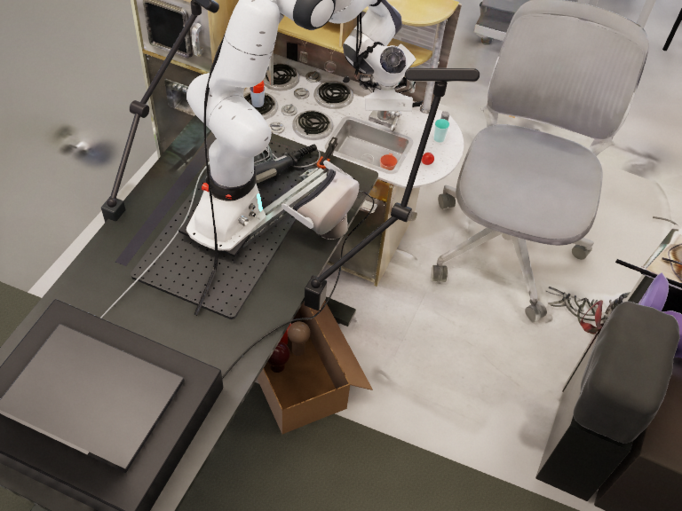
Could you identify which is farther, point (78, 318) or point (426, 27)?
point (426, 27)

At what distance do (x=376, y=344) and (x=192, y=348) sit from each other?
3.211ft

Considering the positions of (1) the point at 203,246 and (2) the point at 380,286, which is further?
(2) the point at 380,286

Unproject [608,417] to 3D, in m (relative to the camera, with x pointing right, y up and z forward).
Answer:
(0.704, -0.426, 2.097)

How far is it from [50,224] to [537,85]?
185.0 cm

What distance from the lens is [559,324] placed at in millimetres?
2880

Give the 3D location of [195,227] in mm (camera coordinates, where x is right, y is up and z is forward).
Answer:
(-378, 73, 2079)

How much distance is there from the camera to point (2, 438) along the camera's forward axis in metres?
1.682

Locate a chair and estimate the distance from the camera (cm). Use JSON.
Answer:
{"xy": [575, 63], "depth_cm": 258.5}

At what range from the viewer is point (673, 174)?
3.375 metres

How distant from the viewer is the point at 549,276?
3009 mm

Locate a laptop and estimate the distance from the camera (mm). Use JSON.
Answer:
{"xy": [54, 389], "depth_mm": 1740}

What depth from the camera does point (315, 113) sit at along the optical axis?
2.639 m

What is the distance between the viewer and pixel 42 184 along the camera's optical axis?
123.51 inches

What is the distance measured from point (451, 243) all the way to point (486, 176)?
0.483 m

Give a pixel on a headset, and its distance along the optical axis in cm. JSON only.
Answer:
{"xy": [335, 202], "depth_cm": 203.6}

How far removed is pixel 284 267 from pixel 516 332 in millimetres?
1104

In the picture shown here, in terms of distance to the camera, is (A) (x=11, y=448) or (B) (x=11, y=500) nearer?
(A) (x=11, y=448)

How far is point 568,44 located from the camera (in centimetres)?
256.9

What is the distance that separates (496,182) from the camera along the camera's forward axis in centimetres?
263.8
